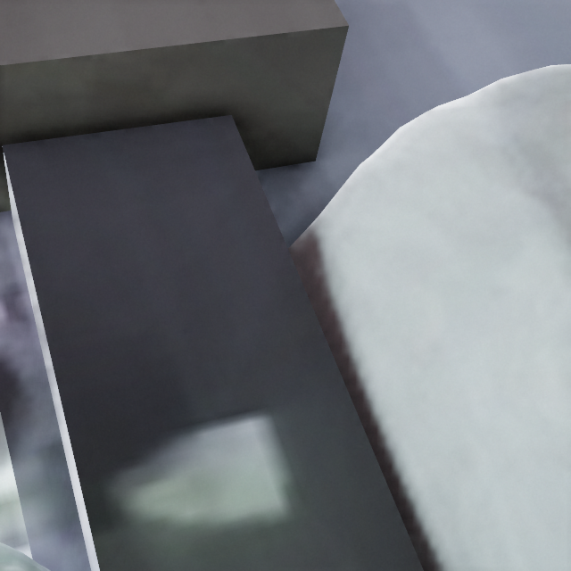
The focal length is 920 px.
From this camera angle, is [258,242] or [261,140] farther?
[261,140]

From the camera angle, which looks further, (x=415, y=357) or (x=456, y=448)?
(x=415, y=357)

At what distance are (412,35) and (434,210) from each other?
0.328 m

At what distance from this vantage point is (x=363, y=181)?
0.532 meters

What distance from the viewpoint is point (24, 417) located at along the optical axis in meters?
0.497

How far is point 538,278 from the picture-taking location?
1.270 ft

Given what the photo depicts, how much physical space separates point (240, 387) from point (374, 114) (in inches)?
11.85

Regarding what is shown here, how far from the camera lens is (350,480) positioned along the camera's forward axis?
0.429m

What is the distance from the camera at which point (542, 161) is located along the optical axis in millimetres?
420

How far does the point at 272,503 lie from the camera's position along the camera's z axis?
41.6 cm

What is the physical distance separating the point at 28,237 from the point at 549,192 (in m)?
0.262

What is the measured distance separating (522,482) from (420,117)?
0.235 m

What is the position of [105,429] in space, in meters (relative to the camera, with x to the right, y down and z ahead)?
(-0.083, 0.066, 0.426)

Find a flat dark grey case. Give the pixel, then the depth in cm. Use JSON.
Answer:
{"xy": [161, 285], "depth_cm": 47.8}

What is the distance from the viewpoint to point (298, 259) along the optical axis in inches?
22.41

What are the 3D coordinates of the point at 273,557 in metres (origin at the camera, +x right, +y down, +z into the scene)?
(-0.005, 0.118, 0.402)

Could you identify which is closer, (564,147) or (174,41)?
(564,147)

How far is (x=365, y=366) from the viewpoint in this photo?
47.3 centimetres
